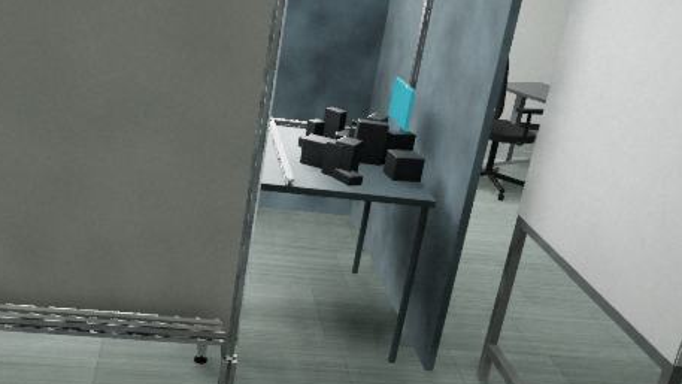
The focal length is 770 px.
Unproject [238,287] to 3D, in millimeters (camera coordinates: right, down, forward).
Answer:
(-247, 229, 1839)

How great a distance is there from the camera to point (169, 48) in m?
1.594

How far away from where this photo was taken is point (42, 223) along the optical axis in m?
1.677

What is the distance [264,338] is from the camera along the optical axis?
331.6 centimetres

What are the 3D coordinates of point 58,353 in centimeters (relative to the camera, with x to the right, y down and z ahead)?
(-109.1, 62.3, 293.4)

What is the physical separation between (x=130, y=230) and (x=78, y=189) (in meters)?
0.148

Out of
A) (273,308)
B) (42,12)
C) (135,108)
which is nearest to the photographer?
(42,12)

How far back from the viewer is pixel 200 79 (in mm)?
1628

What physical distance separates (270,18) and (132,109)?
35.2 centimetres

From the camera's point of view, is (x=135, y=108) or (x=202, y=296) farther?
(x=202, y=296)

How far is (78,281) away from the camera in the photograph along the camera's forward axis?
1.739m

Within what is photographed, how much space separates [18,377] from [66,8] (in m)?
1.717

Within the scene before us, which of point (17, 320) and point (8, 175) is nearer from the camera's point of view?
point (8, 175)

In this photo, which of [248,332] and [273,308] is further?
[273,308]

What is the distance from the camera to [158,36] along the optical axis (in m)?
1.582

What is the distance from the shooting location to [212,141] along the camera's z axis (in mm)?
1679

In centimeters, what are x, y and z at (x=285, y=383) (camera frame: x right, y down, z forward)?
(-21.8, 75.0, 302.3)

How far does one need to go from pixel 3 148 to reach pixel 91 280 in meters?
0.355

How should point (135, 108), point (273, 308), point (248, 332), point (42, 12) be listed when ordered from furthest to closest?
point (273, 308)
point (248, 332)
point (135, 108)
point (42, 12)

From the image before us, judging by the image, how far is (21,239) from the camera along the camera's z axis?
66.19 inches

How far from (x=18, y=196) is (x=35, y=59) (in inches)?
12.03

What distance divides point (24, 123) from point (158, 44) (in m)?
0.330

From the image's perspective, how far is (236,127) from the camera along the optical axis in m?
1.678
